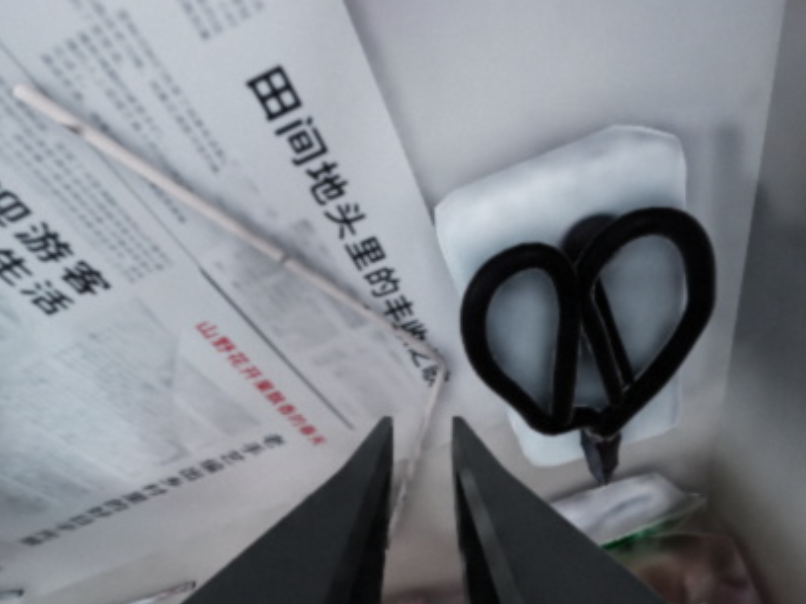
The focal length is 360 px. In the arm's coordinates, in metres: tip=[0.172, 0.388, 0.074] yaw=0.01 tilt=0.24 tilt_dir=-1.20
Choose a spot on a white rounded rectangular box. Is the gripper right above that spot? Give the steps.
White rounded rectangular box: at (603, 184)
Spot straight below the gripper: (411, 327)
Error right in the image ≈ 0.057 m
Error up in the image ≈ 0.067 m
Image right, in the arm's axes = (cos(yaw), sin(yaw)) = (cos(0.01), sin(0.01)) = (1.000, 0.010)
Image up, in the arm's axes = (-sin(yaw), cos(yaw)) = (-0.010, 1.000)
Move = error right × image right + error up × image up = 0.057 × (1.000, 0.010) + 0.067 × (-0.010, 1.000) = (0.056, 0.068) m
Target = tip + move = (0.172, 0.388) + (0.056, 0.068) = (0.228, 0.456) m
Distance to move = √(0.056² + 0.068²) = 0.088 m
Lined up (within 0.02 m)? 0.088 ≥ 0.02, so no
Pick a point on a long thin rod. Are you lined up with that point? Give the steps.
Long thin rod: at (198, 204)
Spot straight below the gripper: (411, 327)
Error right in the image ≈ -0.067 m
Error up in the image ≈ 0.060 m
Image right, in the arm's axes = (cos(yaw), sin(yaw)) = (cos(0.01), sin(0.01)) = (1.000, 0.010)
Image up, in the arm's axes = (-sin(yaw), cos(yaw)) = (-0.010, 1.000)
Move = error right × image right + error up × image up = -0.067 × (1.000, 0.010) + 0.060 × (-0.010, 1.000) = (-0.068, 0.059) m
Target = tip + move = (0.172, 0.388) + (-0.068, 0.059) = (0.104, 0.447) m
Distance to move = √((-0.068)² + 0.059²) = 0.090 m
Lined up (within 0.02 m)? 0.090 ≥ 0.02, so no
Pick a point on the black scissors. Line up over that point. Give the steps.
Black scissors: at (597, 435)
Spot straight below the gripper: (411, 327)
Error right in the image ≈ 0.079 m
Error up in the image ≈ -0.040 m
Image right, in the arm's axes = (cos(yaw), sin(yaw)) = (cos(0.01), sin(0.01)) = (1.000, 0.010)
Image up, in the arm's axes = (-sin(yaw), cos(yaw)) = (-0.010, 1.000)
Move = error right × image right + error up × image up = 0.079 × (1.000, 0.010) + (-0.040) × (-0.010, 1.000) = (0.079, -0.039) m
Target = tip + move = (0.172, 0.388) + (0.079, -0.039) = (0.251, 0.349) m
Distance to move = √(0.079² + (-0.039)²) = 0.088 m
Lined up before the move (within 0.02 m)? 0.088 ≥ 0.02, so no
